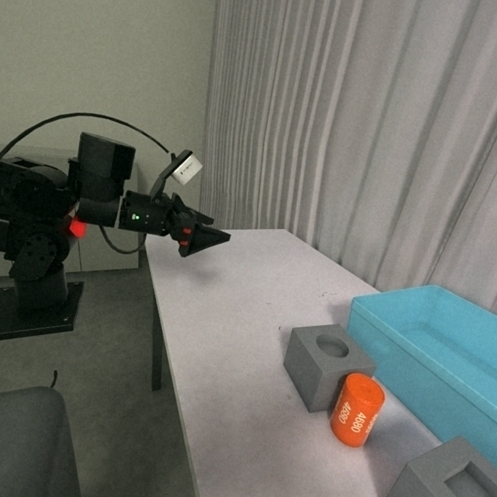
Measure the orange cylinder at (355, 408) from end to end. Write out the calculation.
True span ≈ 9.2 cm
Opposite edges: (340, 441), (370, 378)
Span in the image = √((370 - 340)² + (441 - 378)²) = 70 px
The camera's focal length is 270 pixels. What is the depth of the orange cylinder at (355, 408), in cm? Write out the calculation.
Depth = focal length · true span / span in the image = 270 · 9.2 / 70 = 35.5 cm
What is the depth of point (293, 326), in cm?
56.7
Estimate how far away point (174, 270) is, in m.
0.73
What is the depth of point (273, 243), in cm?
100.9
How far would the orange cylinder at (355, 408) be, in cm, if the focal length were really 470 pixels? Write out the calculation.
Depth = focal length · true span / span in the image = 470 · 9.2 / 70 = 61.8 cm
